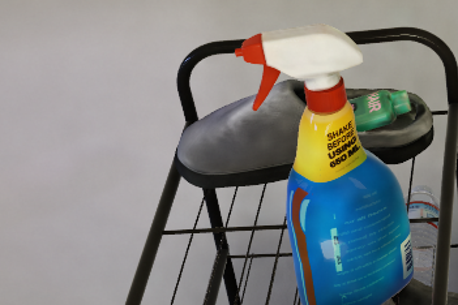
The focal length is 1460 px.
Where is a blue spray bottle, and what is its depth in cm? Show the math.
Position in the image: (343, 187)
Edges: (287, 220), (404, 200)
Span in the image = √((404 − 287)² + (220 − 200)²) = 119 px
Physical span ≈ 10.2 cm
Depth = focal length × physical span ÷ span in the image = 1460 × 10.2 ÷ 119 = 125.1 cm
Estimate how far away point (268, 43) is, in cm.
114.7
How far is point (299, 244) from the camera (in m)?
1.253
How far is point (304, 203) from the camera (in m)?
1.225
